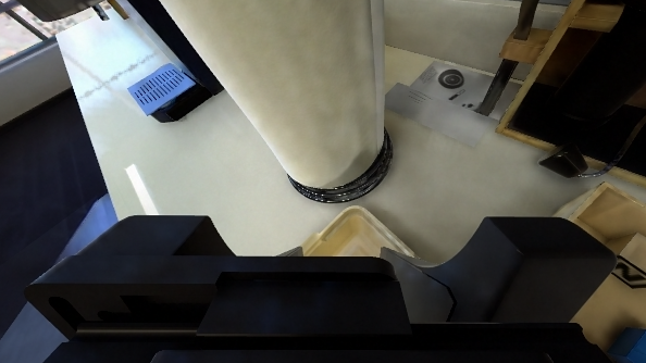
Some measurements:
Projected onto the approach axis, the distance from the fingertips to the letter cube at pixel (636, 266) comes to 12 millimetres.
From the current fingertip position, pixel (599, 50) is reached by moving 250 millimetres right, 125 millimetres up and 127 millimetres forward.
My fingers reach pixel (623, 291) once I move 248 millimetres right, 65 millimetres down and 12 millimetres forward.
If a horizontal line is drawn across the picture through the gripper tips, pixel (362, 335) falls below it.
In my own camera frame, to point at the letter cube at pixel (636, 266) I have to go down.
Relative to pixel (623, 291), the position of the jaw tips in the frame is higher.
